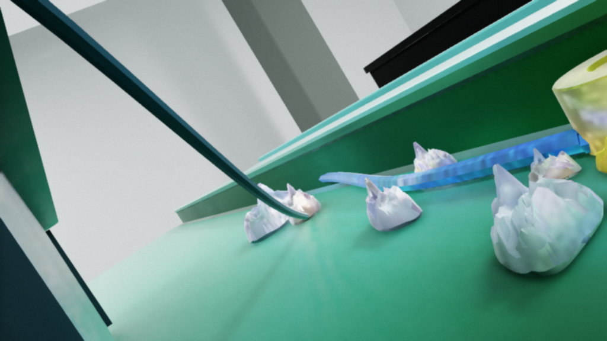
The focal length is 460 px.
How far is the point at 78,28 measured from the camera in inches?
5.05

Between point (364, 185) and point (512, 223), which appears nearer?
point (512, 223)

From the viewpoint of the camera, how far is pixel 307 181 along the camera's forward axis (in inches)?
26.19

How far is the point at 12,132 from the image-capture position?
0.158m

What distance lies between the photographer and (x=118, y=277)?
1126mm

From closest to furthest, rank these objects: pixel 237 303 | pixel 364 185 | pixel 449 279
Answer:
pixel 449 279, pixel 237 303, pixel 364 185

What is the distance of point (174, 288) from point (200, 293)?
125 millimetres

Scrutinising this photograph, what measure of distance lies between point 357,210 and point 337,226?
0.024 m

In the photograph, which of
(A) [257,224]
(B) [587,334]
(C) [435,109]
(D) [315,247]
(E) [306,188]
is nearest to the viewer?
(B) [587,334]

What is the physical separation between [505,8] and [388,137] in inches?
26.97

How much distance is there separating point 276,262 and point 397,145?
0.551 ft

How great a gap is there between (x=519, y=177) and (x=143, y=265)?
0.967m

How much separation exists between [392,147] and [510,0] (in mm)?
677

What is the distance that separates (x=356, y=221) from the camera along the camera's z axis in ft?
1.145

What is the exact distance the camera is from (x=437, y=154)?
323 millimetres

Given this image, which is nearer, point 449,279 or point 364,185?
point 449,279

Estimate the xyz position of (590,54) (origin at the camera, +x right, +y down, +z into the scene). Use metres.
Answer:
(0.161, -0.065, 0.257)

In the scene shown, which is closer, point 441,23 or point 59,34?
point 59,34

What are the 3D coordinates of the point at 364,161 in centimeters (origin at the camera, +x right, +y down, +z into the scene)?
(6.8, -1.0, 51.1)

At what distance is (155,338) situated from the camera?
36.4cm

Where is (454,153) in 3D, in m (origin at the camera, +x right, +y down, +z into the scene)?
(0.128, -0.015, 0.387)

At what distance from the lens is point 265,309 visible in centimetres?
27.8

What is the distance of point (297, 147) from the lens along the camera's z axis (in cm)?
62.5
